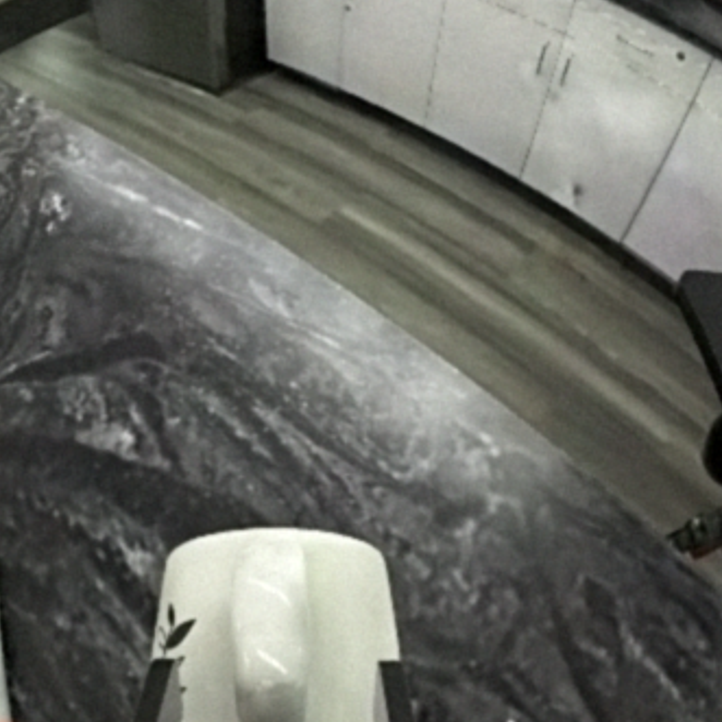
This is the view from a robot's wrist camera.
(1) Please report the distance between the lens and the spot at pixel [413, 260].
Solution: approx. 1.75 m
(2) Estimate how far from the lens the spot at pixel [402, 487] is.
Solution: approx. 0.30 m
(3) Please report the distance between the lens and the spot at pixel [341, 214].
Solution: approx. 1.84 m
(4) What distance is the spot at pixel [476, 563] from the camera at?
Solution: approx. 0.28 m
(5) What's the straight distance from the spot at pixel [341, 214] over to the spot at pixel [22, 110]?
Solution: approx. 1.40 m
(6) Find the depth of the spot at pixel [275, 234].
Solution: approx. 1.76 m
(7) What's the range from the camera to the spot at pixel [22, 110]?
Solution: approx. 0.48 m
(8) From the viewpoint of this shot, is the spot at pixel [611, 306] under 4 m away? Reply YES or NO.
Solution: YES
